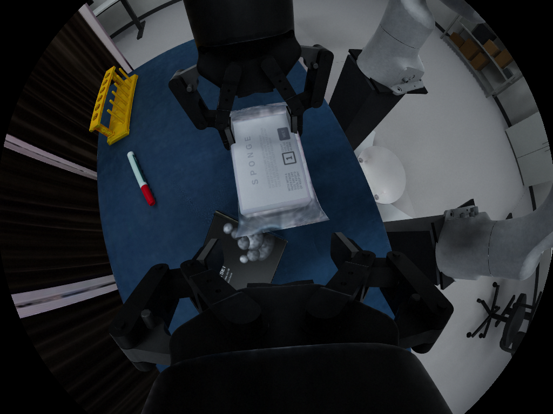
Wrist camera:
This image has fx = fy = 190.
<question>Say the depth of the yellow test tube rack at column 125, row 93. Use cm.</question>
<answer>34.5 centimetres</answer>
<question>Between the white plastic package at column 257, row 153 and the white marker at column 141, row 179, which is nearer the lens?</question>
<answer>The white plastic package</answer>
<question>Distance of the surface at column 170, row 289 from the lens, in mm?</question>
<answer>91 millimetres</answer>
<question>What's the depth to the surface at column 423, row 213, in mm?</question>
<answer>1053 millimetres</answer>
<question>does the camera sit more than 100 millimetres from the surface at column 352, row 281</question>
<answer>Nope</answer>
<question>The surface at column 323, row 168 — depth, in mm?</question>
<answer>346 millimetres</answer>
